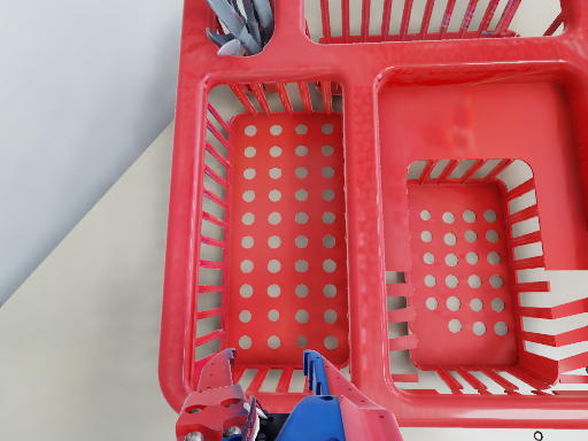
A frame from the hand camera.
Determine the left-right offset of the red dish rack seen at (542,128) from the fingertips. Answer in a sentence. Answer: The off-center distance of the red dish rack seen at (542,128) from the gripper centerline is 0.174 meters to the right.
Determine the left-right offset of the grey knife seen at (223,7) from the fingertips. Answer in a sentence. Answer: The off-center distance of the grey knife seen at (223,7) from the gripper centerline is 0.034 meters to the left.
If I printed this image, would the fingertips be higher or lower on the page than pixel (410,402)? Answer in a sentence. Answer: The fingertips are higher in the image.
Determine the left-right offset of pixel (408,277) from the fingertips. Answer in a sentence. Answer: The off-center distance of pixel (408,277) from the gripper centerline is 0.095 meters to the right.
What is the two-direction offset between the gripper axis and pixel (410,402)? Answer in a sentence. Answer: To line the gripper up with pixel (410,402) in its own frame, it should move 0.074 meters to the right and 0.032 meters down.
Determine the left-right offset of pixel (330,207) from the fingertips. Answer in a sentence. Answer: The off-center distance of pixel (330,207) from the gripper centerline is 0.039 meters to the right.
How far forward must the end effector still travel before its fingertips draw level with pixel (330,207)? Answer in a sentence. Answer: Depth-wise, along the approach, pixel (330,207) lies in front of the fingers by 0.111 meters.
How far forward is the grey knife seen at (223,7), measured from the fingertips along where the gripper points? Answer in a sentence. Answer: The forward distance from the fingertips along the gripper's axis to the grey knife seen at (223,7) is 0.077 meters.
